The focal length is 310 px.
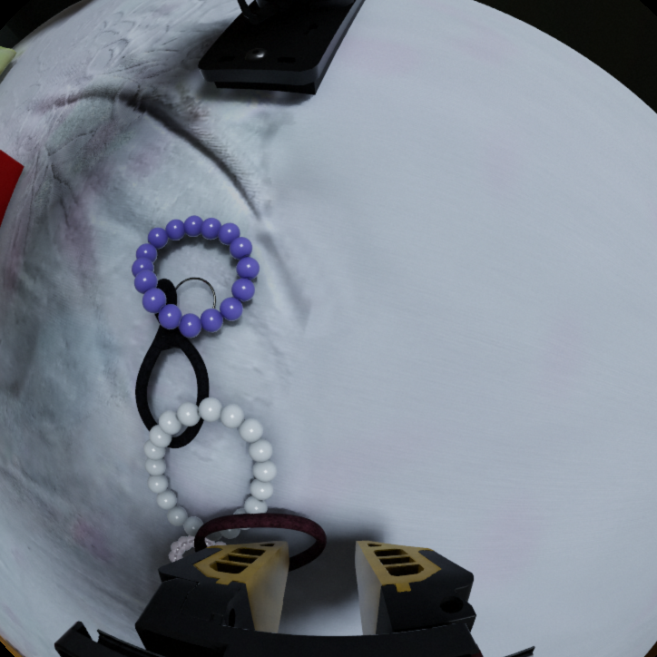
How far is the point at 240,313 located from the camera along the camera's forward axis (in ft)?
0.408

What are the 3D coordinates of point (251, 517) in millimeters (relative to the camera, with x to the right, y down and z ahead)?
(-32, 77, 109)

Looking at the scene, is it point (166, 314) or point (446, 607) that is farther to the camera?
point (166, 314)

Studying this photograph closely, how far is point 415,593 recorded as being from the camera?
5.5 centimetres

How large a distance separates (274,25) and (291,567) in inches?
11.38

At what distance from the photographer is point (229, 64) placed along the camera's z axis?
0.119m

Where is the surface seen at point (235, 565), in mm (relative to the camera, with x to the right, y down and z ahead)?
(-30, 74, 75)

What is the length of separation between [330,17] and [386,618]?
26.7cm

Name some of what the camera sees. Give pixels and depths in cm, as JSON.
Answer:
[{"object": "white beaded bracelet", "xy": [160, 434], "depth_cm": 11.1}, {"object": "maroon hair band", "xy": [299, 522], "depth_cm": 11.1}, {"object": "black hair tie", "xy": [166, 337], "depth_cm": 12.1}, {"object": "purple beaded bracelet", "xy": [230, 313], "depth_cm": 12.1}]

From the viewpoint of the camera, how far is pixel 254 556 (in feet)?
0.281

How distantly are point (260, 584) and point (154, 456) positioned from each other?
71 mm

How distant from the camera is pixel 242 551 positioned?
9.6cm

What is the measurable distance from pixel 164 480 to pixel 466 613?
0.426ft

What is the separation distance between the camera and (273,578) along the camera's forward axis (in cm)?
8.6

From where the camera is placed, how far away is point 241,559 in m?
0.085

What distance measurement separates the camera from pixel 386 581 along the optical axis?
0.206 ft

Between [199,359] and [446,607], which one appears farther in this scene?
[199,359]
